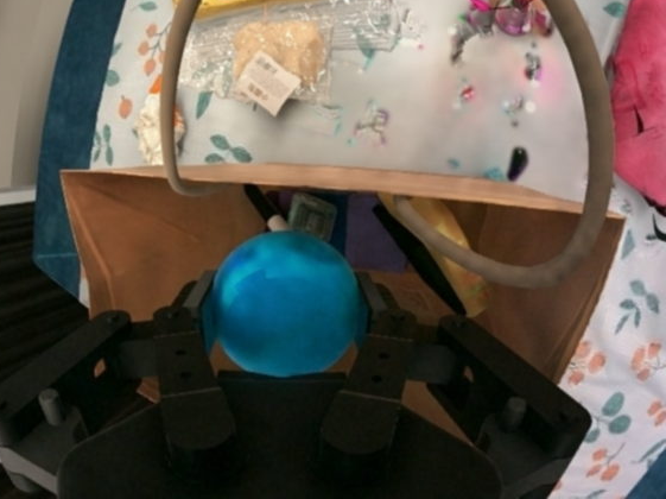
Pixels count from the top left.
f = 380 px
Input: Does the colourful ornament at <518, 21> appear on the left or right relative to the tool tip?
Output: right
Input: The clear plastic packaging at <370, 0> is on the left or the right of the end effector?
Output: right
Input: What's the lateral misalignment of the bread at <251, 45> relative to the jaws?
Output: left: 3.5cm
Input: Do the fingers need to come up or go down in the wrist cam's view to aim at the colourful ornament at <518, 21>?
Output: up
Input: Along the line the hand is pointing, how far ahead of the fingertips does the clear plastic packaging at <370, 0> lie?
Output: 18.5cm
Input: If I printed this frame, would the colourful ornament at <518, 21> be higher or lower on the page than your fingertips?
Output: higher
